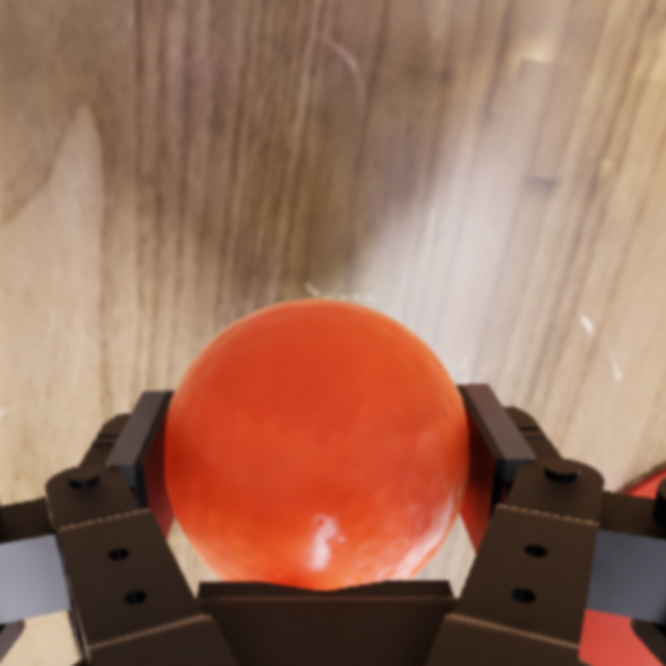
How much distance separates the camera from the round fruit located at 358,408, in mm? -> 119 millimetres
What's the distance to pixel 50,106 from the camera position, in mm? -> 194 millimetres
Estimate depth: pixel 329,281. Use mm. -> 212 millimetres
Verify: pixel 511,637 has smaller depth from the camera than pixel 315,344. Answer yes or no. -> yes
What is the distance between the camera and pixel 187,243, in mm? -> 207 millimetres
